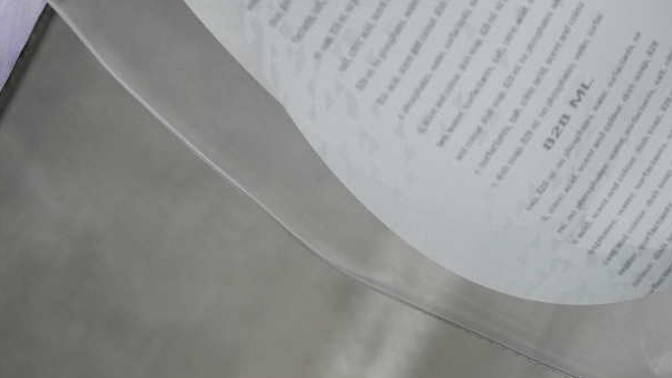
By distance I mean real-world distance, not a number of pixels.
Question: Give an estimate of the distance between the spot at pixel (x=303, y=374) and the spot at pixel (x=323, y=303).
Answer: Roughly 22 millimetres

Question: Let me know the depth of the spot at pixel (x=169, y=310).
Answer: Roughly 395 millimetres

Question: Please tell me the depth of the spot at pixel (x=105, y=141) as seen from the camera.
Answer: Roughly 379 millimetres

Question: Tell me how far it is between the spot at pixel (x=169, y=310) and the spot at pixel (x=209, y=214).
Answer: Roughly 30 millimetres

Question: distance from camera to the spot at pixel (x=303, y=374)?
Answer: Roughly 415 millimetres

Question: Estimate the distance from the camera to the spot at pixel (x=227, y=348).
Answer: Roughly 404 millimetres

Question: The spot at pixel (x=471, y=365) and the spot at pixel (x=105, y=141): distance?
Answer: Roughly 120 millimetres

